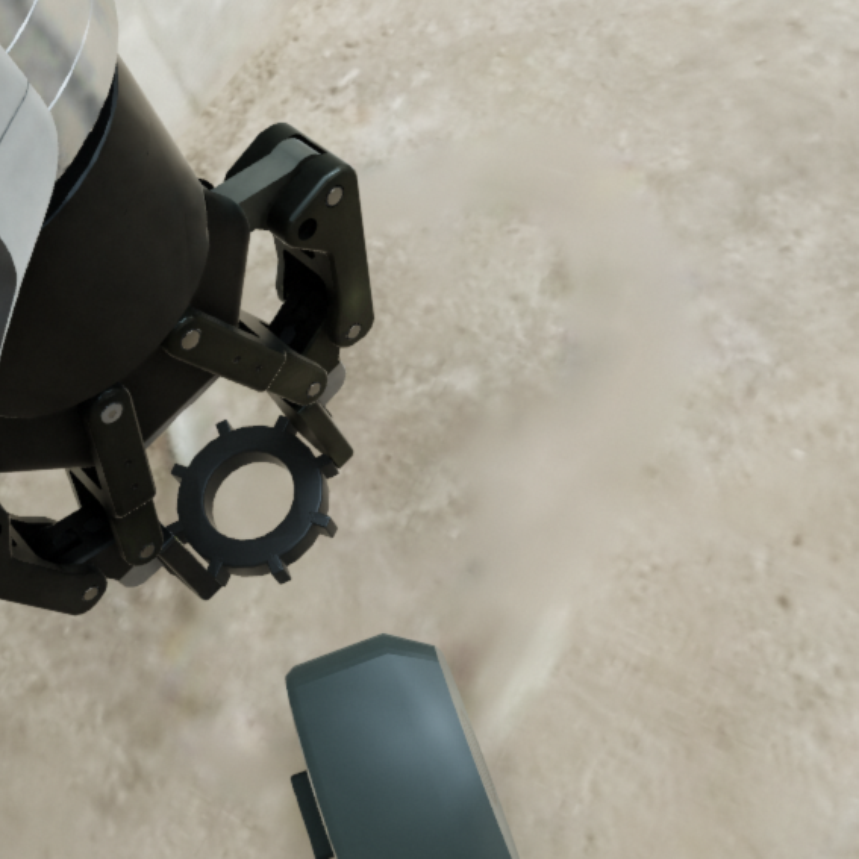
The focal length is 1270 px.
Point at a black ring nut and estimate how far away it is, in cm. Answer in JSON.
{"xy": [268, 441], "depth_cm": 38.3}
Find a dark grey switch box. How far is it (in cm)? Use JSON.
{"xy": [415, 774], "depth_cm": 37.7}
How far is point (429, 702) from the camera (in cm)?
38.6
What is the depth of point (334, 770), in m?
0.383
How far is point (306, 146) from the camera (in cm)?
30.7
